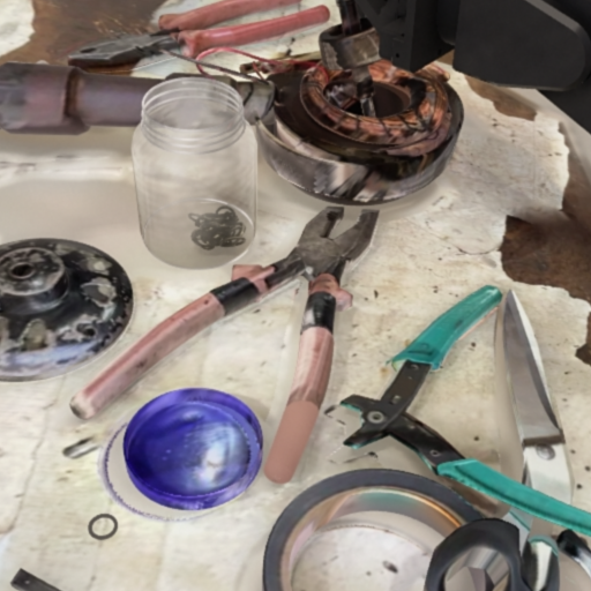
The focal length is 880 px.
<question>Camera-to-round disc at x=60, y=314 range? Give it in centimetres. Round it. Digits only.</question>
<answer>52</answer>
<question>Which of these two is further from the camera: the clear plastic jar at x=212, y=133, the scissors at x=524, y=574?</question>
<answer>clear plastic jar</answer>
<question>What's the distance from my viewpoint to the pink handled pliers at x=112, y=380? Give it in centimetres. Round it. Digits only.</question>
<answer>49</answer>
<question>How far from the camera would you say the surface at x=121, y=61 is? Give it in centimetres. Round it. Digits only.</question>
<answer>76</answer>
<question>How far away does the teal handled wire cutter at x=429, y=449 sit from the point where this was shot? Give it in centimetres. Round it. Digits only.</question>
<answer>46</answer>
